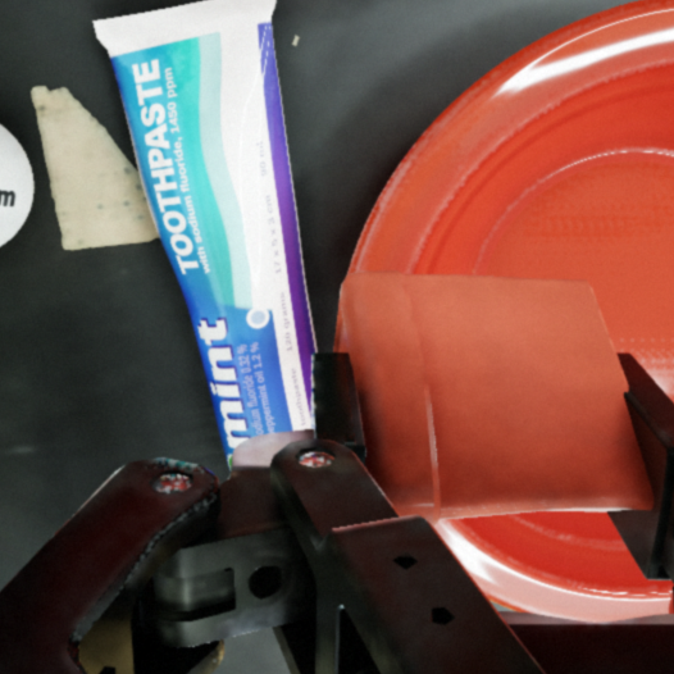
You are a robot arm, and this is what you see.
Distance of the small beige scrap seen at [104, 212] relative to the toothpaste tube seen at [235, 256]? -> The estimated distance from the small beige scrap seen at [104, 212] to the toothpaste tube seen at [235, 256] is 5.0cm.
Is it the case that the small beige scrap seen at [104, 212] is closer to the camera than the red cylinder seen at [527, 400]? Answer yes or no. -> No.
Which one is less deep in the scene, the spot at pixel [374, 414] or the toothpaste tube seen at [235, 256]? -> In the comparison between the spot at pixel [374, 414] and the toothpaste tube seen at [235, 256], the closer to the camera is the spot at pixel [374, 414].
Compute the depth of the spot at pixel [668, 73] in camera coordinates. -> The z-distance from the camera to the spot at pixel [668, 73] is 23.6cm.
what depth is the spot at pixel [51, 119] at -> The spot at pixel [51, 119] lies at roughly 27.4cm from the camera.
If you stretched a string from the spot at pixel [51, 119] straight to the spot at pixel [40, 370], how long would it be? -> The 3D distance between the spot at pixel [51, 119] and the spot at pixel [40, 370] comes to 7.9cm.
